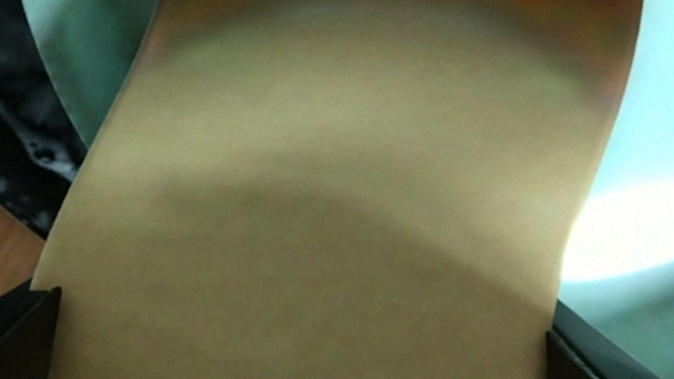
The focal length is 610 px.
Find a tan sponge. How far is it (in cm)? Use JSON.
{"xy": [351, 261], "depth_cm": 7.4}
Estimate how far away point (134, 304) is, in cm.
7.4
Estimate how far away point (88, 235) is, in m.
0.08
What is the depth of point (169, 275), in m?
0.07
